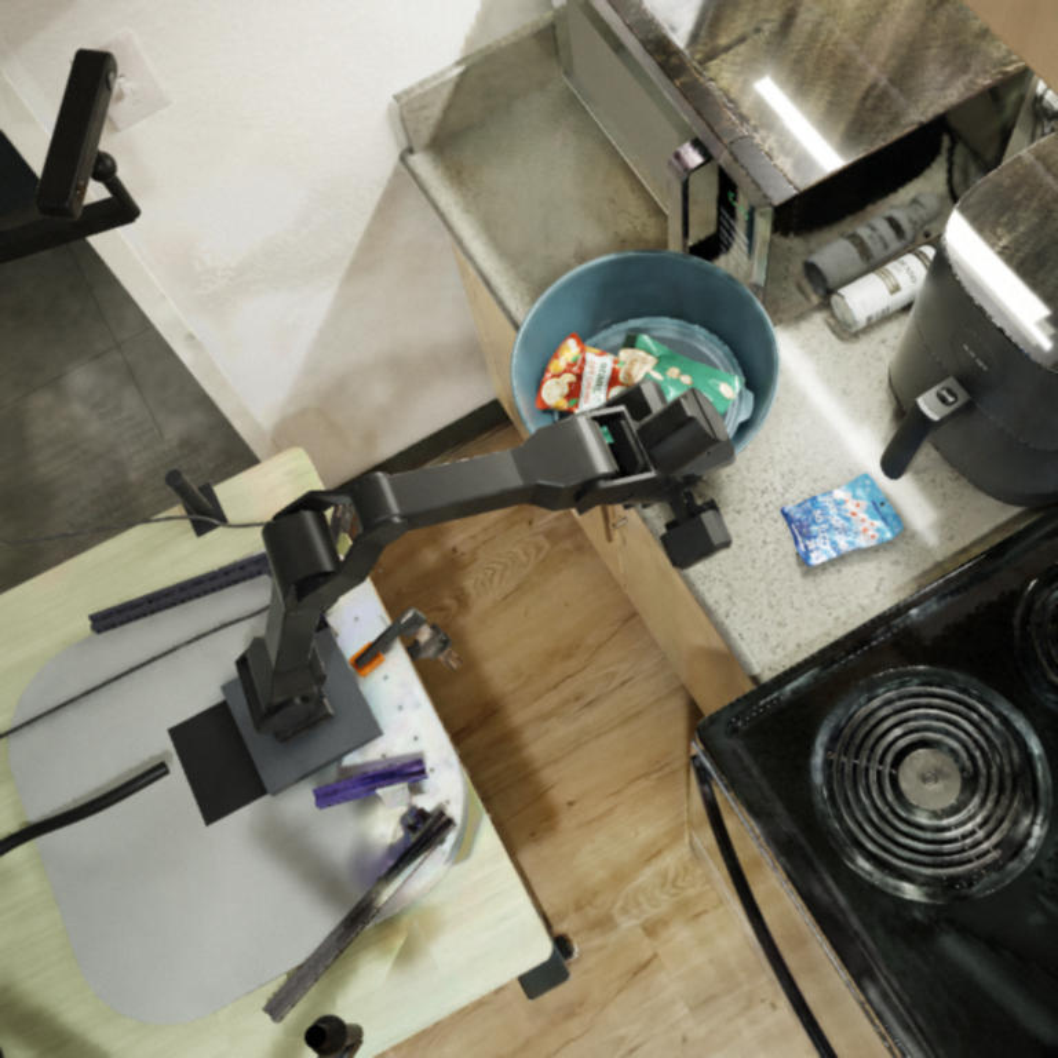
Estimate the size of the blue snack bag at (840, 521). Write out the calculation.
Actual size ≈ 11.4 cm
Edge pixels: (793, 541), (888, 502)
Size in pixels = sqrt((888 - 793)^2 + (541 - 502)^2) = 103 px
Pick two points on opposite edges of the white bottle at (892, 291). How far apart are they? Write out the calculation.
Actual size ≈ 5.1 cm
Edge pixels: (880, 268), (900, 307)
Size in pixels = sqrt((900 - 880)^2 + (307 - 268)^2) = 44 px
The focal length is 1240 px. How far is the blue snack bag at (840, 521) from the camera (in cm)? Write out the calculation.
Depth = focal length * actual size / size in pixels = 1240 * 11.4 / 103 = 137.2 cm
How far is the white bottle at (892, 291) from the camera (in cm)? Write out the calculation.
Depth = focal length * actual size / size in pixels = 1240 * 5.1 / 44 = 143.7 cm
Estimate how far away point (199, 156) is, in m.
1.50
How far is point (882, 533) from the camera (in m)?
1.38
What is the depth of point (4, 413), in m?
2.62
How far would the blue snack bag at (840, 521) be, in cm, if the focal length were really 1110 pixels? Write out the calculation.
Depth = focal length * actual size / size in pixels = 1110 * 11.4 / 103 = 122.9 cm
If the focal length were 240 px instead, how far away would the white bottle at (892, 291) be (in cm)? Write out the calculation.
Depth = focal length * actual size / size in pixels = 240 * 5.1 / 44 = 27.8 cm
